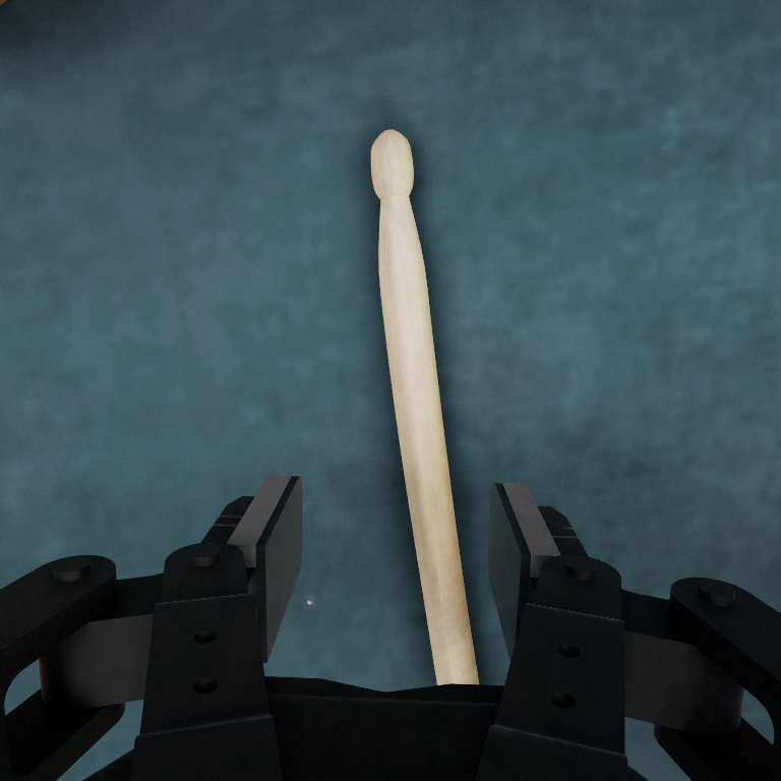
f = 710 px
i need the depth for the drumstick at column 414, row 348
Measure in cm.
22.4
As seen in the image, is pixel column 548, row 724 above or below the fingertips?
below
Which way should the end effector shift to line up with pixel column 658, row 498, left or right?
right
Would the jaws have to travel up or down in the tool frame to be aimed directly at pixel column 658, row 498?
down
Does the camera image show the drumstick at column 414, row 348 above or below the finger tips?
above
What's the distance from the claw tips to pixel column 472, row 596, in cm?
12.1
